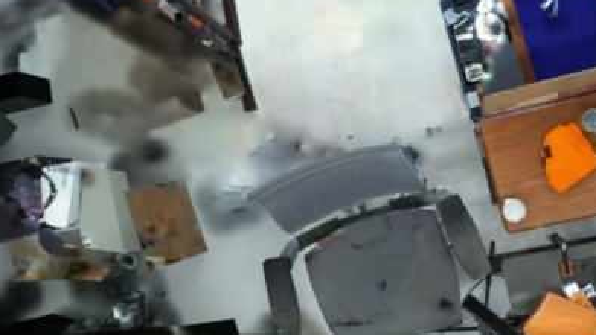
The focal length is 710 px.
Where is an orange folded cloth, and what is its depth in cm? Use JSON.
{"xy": [558, 154], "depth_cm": 209.4}
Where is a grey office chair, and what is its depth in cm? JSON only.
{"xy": [397, 277], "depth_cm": 238.7}
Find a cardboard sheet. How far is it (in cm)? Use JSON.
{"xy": [500, 104], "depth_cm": 210.9}
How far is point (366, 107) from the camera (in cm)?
300.5
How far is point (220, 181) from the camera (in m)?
3.081
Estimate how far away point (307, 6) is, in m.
3.123
